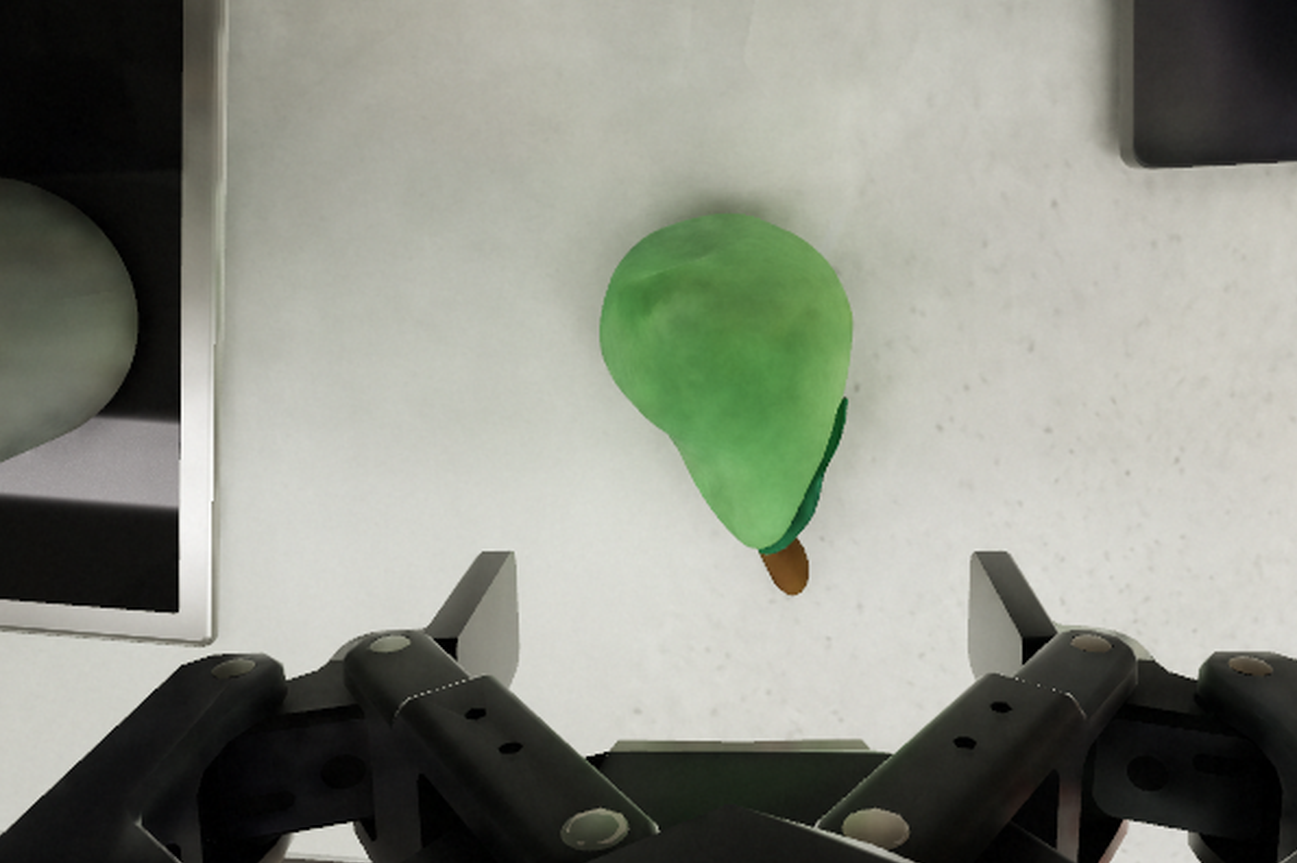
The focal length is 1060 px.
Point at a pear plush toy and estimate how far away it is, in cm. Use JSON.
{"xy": [696, 312], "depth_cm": 22.9}
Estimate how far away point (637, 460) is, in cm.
30.1
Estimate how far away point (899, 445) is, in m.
0.301
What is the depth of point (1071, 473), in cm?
30.3
